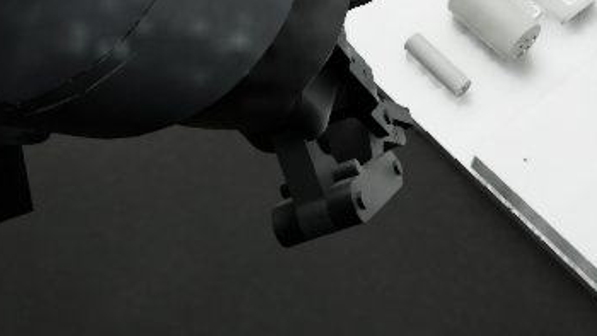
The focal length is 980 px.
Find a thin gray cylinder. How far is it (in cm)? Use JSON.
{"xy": [427, 57], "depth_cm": 63.3}
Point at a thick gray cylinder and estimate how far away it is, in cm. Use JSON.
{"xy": [509, 17], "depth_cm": 64.2}
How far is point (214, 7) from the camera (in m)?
0.17
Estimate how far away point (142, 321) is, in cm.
50.6
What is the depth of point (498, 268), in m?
0.56
